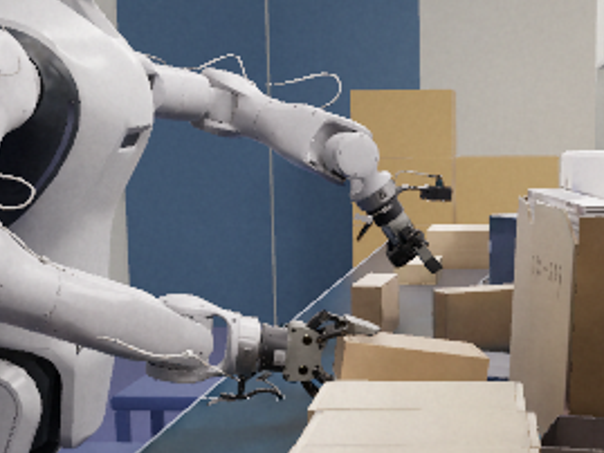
- depth of the point at (43, 234): 1.68 metres
- distance camera to the point at (495, 330): 2.10 metres
- depth separation the point at (39, 436) to the point at (263, 122): 0.39 metres
- Euclidean distance the point at (39, 436) to the point at (205, 438): 0.30 metres
- sensor-to-point at (205, 438) distance: 1.57 metres
- the point at (540, 243) depth value: 1.54 metres
- the point at (86, 375) distance from viewpoint: 1.73 metres
- line length the point at (540, 243) to the point at (495, 330): 0.58 metres
